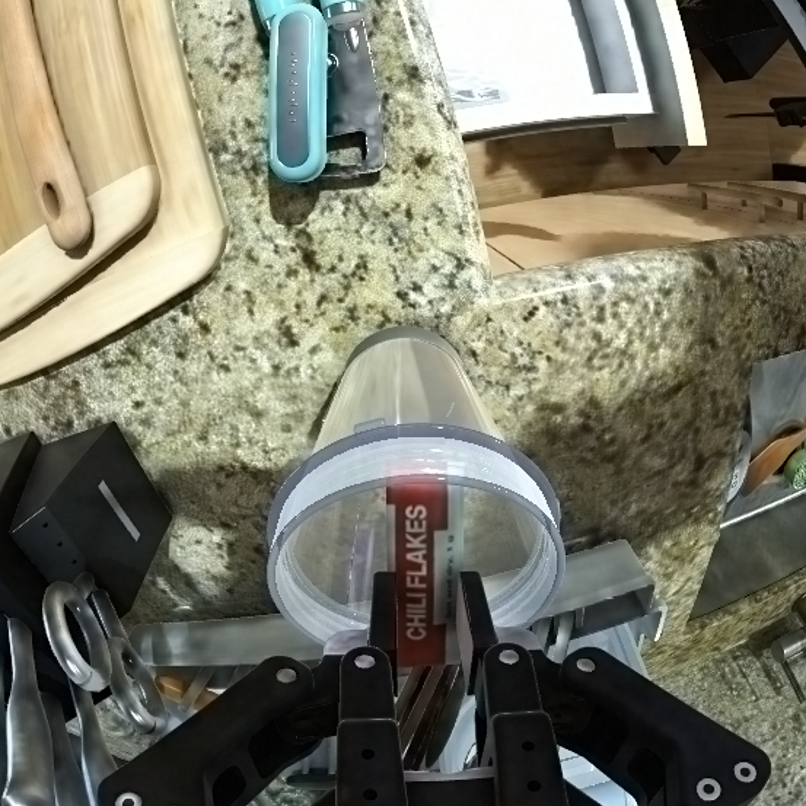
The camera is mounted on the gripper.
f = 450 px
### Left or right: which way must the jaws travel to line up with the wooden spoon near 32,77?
From the hand's current position, the wooden spoon near 32,77 is to the left.

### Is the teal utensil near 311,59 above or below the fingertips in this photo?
The teal utensil near 311,59 appears above the fingertips in the photo.

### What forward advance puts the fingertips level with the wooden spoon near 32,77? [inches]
Along the tool axis, the wooden spoon near 32,77 sits beyond the tool tip by 1.6 in.

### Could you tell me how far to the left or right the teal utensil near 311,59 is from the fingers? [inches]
Taken left-right from the claw, the teal utensil near 311,59 is located 1.8 in left.

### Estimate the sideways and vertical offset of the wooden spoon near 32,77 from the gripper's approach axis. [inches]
The alignment correction needed for the wooden spoon near 32,77 in the gripper's frame is 7.6 in left and 8.9 in up.

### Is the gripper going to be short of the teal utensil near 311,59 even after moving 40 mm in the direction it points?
yes

